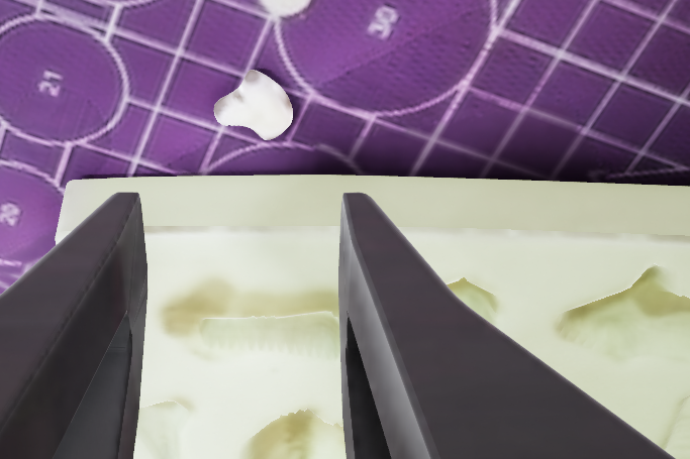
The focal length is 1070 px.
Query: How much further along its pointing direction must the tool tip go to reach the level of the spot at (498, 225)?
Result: about 0.020 metres
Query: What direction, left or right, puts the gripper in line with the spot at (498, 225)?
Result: right
